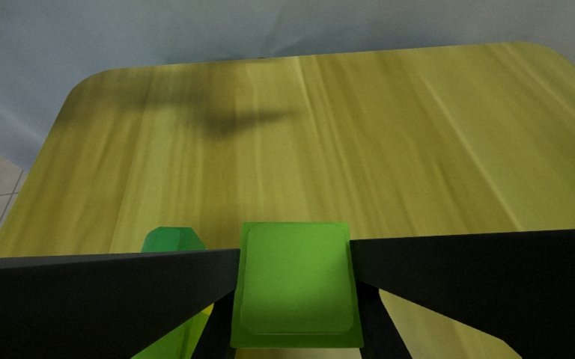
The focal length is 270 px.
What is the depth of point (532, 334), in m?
0.02
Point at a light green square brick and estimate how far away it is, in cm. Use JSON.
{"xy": [310, 260], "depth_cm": 6.8}
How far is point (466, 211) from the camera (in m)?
0.22
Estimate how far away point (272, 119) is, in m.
0.28
